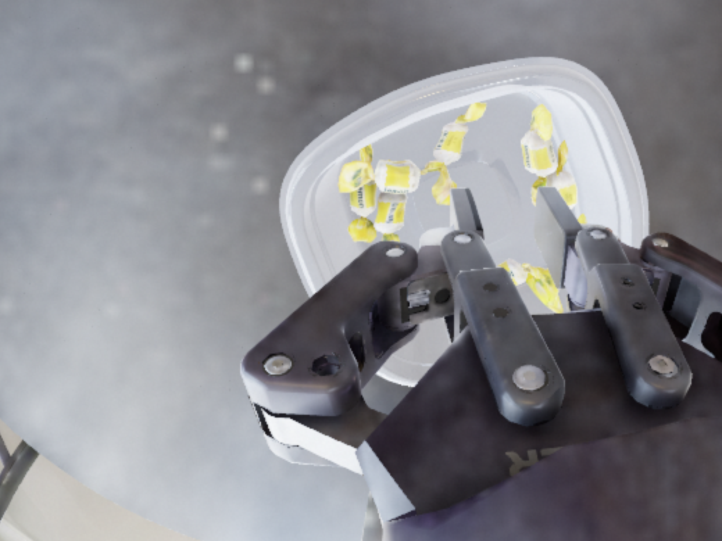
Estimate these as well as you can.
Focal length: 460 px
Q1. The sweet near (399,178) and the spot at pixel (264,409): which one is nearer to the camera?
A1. spot at pixel (264,409)

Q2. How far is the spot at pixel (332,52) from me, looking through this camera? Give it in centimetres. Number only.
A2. 22.1

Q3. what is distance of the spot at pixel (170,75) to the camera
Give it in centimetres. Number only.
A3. 23.5

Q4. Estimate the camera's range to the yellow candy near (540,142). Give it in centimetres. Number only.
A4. 21.7

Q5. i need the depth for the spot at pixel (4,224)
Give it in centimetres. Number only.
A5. 30.7

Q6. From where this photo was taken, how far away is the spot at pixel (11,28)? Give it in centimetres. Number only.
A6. 22.2

